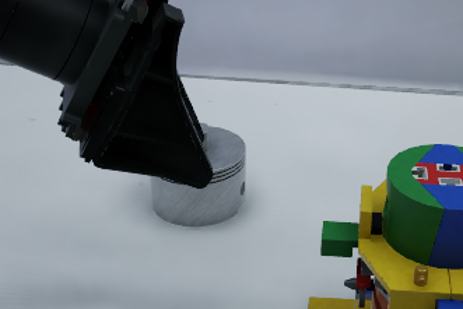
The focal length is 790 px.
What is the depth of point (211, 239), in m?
0.68
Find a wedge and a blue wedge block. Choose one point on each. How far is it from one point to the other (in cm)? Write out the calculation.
Wedge: pixel (439, 178), depth: about 48.0 cm
Blue wedge block: pixel (452, 252), depth: about 46.1 cm
Offset in the image plane: about 4.1 cm
Depth offset = 48.0 - 46.1 = 1.9 cm
Distance = sqrt(offset in the image plane^2 + depth offset^2) = sqrt(4.1^2 + 1.9^2) = 4.5 cm
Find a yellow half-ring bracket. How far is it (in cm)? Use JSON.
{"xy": [413, 295], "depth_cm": 44.6}
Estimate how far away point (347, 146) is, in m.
0.84
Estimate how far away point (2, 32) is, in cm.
43.9
